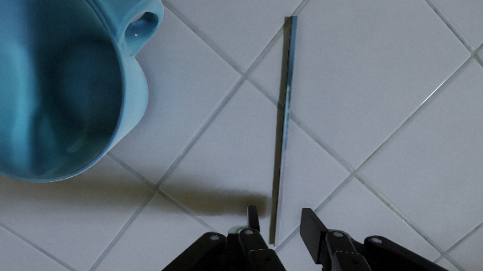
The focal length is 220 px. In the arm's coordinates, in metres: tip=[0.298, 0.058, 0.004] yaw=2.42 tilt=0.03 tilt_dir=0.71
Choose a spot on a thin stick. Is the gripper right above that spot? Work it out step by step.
Thin stick: pixel (292, 28)
Going straight down, the gripper lands at: (274, 208)
Gap right in the picture ≈ 0.003 m
Gap up in the picture ≈ 0.132 m
Picture right, in the arm's axes = (cos(yaw), sin(yaw)) = (cos(2.42), sin(2.42)) = (-0.751, 0.661)
Picture up, in the arm's axes = (-sin(yaw), cos(yaw)) = (-0.661, -0.751)
Move = gap right · picture right + gap up · picture up = 0.003 · (-0.751, 0.661) + 0.132 · (-0.661, -0.751) = (-0.090, -0.097) m
Goal = tip + move = (0.298, 0.058) + (-0.090, -0.097) = (0.208, -0.039) m
Distance to move = √((-0.090)² + (-0.097)²) = 0.132 m
Lined up (within 0.02 m)? 0.132 ≥ 0.02, so no
